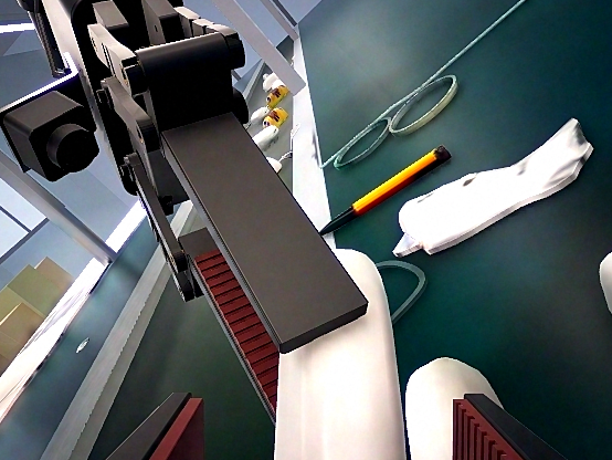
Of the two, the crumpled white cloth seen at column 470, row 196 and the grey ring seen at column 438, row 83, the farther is the grey ring.
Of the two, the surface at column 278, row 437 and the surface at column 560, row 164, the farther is the surface at column 560, row 164.
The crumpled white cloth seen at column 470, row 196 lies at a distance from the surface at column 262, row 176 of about 21.7 centimeters.
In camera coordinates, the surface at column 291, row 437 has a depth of 11.0 centimeters.
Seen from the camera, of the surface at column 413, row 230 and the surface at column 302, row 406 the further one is the surface at column 413, row 230.
